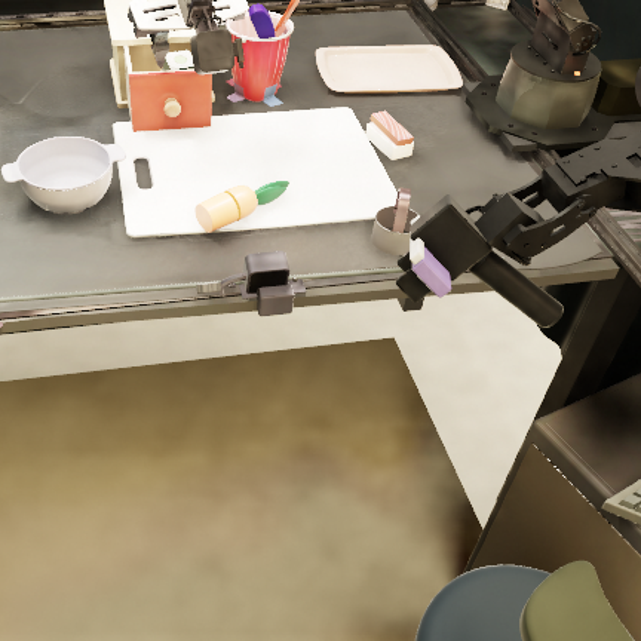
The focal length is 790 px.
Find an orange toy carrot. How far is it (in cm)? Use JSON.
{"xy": [245, 204], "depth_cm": 97.5}
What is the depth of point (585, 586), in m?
0.67
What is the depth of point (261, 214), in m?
1.01
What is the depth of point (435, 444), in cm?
170.1
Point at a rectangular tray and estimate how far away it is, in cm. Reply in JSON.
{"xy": [416, 61], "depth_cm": 132.5}
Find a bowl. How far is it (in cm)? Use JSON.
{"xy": [61, 171], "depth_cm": 105.8}
